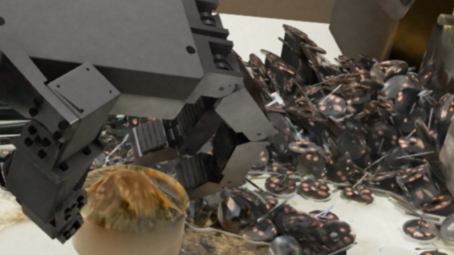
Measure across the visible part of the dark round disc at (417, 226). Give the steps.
True size ≈ 2.5 cm
Edge pixels: (403, 223), (437, 230)
Apparent size = √((437 − 403)² + (230 − 223)²) = 35 px
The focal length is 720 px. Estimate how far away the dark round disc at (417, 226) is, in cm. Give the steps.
Distance from the camera = focal length × true size ÷ apparent size = 720 × 2.5 ÷ 35 = 51.4 cm
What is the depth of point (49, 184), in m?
0.329
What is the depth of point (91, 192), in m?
0.423
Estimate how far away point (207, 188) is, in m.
0.460
